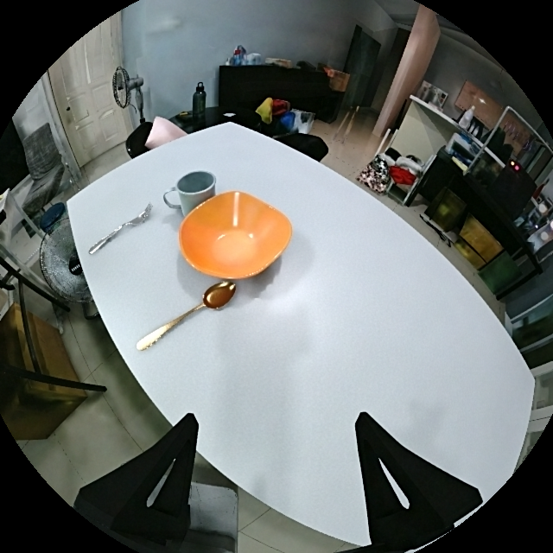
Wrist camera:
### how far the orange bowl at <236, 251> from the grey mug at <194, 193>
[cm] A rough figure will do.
14

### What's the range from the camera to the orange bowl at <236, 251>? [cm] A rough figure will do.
41

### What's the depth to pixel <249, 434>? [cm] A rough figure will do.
26

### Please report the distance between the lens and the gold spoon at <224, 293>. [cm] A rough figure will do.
36

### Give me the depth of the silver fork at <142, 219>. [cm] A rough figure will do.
42

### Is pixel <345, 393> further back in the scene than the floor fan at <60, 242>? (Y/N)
N.

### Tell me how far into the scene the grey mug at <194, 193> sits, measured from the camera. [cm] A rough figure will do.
37

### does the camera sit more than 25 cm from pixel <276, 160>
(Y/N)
Y.

